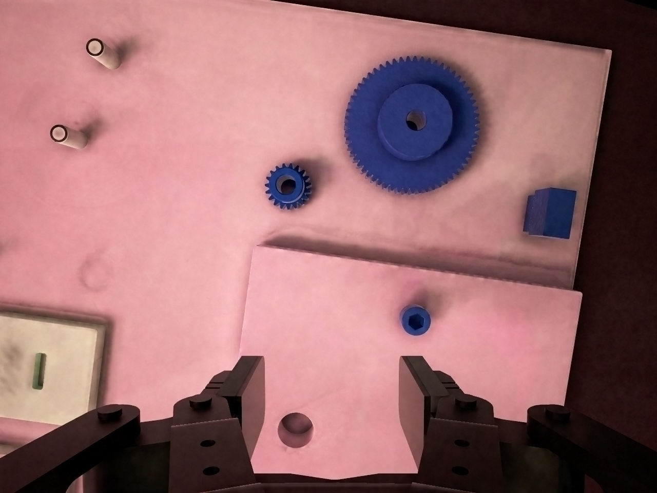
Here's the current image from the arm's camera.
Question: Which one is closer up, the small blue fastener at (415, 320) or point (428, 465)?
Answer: point (428, 465)

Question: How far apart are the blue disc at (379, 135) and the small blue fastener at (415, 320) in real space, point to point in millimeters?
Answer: approximately 83 mm

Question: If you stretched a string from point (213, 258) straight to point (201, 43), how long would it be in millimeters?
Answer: approximately 100 mm

